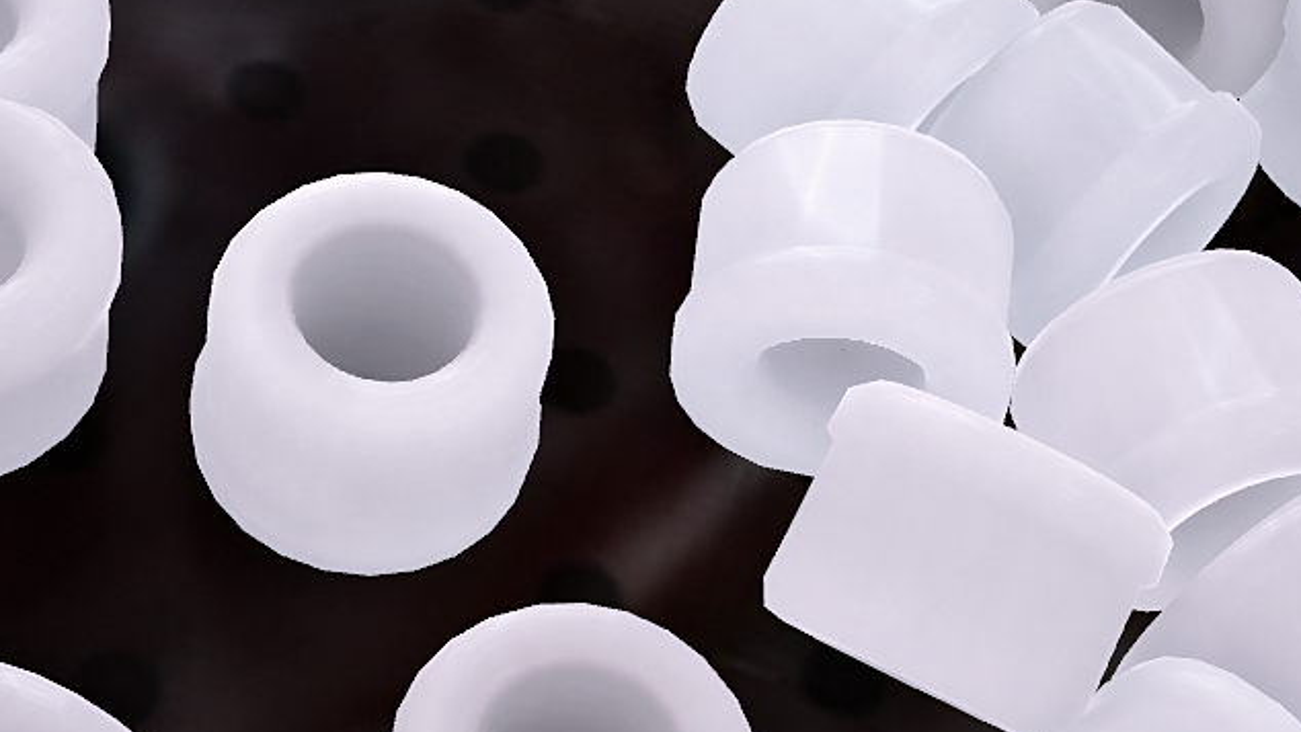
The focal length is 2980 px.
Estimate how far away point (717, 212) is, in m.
0.210
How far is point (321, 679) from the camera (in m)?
0.197
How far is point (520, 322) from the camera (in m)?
0.196
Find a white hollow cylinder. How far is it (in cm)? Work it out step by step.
Location: (889, 556)
Edge pixels: (812, 483), (1120, 636)
Size in the image = sqrt((1120 - 812)^2 + (636 - 483)^2) = 344 px
Physical size: about 2.2 cm
Distance from the camera = focal length * physical size / size in the image = 2980 * 2.2 / 344 = 19.1 cm
